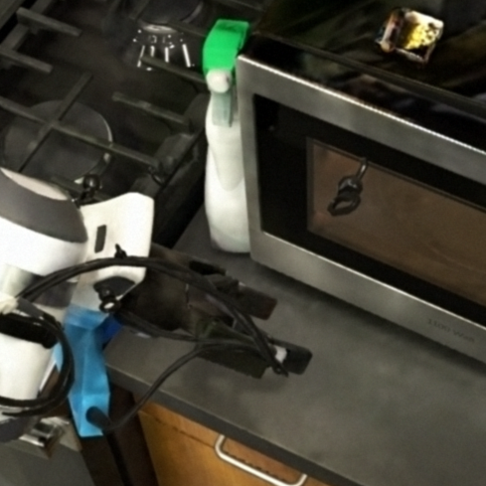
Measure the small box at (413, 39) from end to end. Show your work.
Physical span ≈ 4.4 cm
Edge pixels: (381, 27), (434, 47)
Span in pixels = √((434 - 381)² + (47 - 27)²) = 57 px
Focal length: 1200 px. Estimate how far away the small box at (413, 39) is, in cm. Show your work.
Depth = focal length × physical span / span in pixels = 1200 × 4.4 / 57 = 92.6 cm
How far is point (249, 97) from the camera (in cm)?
99.4
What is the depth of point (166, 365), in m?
1.183
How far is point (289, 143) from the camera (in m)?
1.021
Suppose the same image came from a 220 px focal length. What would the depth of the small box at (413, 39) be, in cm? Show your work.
Depth = focal length × physical span / span in pixels = 220 × 4.4 / 57 = 17.0 cm
